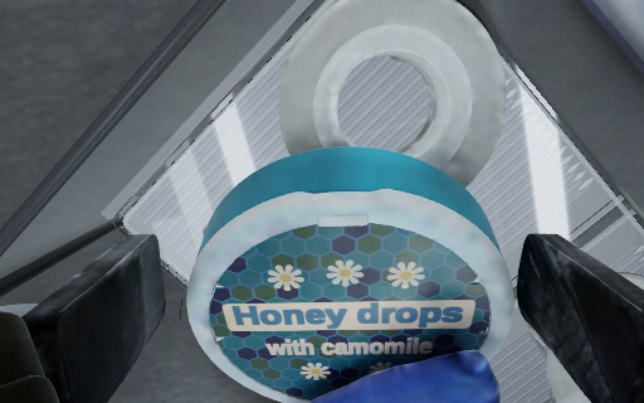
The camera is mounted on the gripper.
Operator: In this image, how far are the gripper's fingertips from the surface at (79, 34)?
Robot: about 94 mm
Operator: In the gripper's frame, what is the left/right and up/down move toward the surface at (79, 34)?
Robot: left by 72 mm / up by 57 mm
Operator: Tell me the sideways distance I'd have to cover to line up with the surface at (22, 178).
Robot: left by 95 mm
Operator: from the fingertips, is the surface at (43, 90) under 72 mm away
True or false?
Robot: false
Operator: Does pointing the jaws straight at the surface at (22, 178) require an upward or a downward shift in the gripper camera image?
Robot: up
